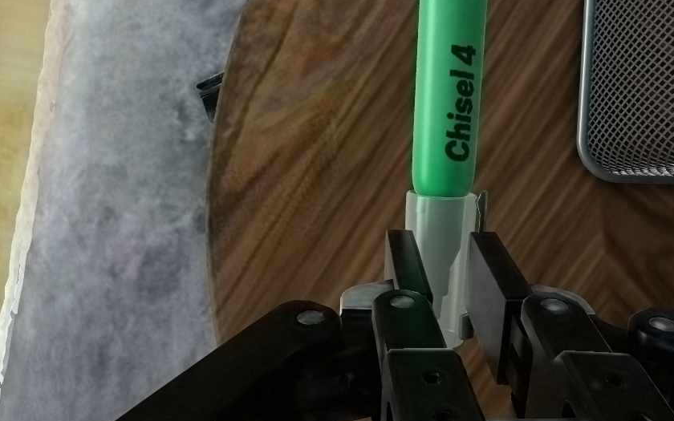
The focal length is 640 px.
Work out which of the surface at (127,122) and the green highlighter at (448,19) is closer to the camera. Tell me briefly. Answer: The green highlighter at (448,19), I think.
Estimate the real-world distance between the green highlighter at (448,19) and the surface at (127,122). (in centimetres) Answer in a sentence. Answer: My estimate is 66.3 centimeters.
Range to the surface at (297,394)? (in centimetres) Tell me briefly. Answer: Approximately 12.3 centimeters.
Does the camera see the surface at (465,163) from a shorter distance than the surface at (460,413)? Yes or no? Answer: No.
